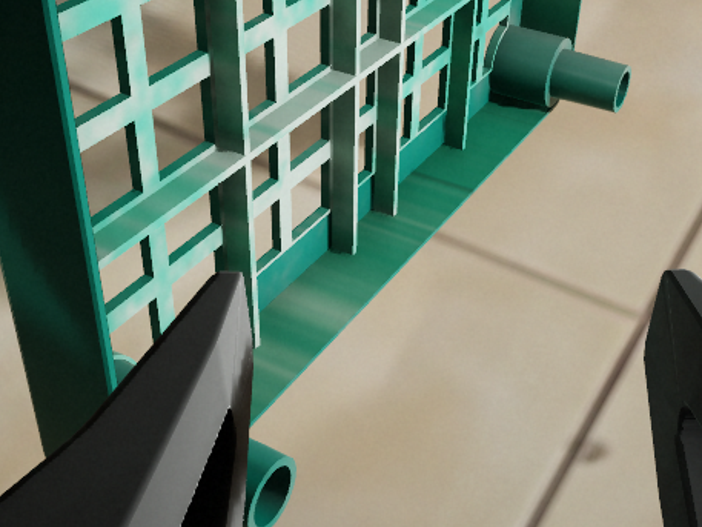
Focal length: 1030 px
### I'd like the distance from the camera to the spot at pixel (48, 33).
Approximately 136 millimetres.

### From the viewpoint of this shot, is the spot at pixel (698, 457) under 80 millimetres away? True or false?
False.

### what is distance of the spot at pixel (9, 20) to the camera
Approximately 139 millimetres.

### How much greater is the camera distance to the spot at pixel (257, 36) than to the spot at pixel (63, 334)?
Approximately 40 millimetres.

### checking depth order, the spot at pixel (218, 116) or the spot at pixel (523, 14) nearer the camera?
The spot at pixel (218, 116).

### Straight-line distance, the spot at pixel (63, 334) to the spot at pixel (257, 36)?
Approximately 76 millimetres.

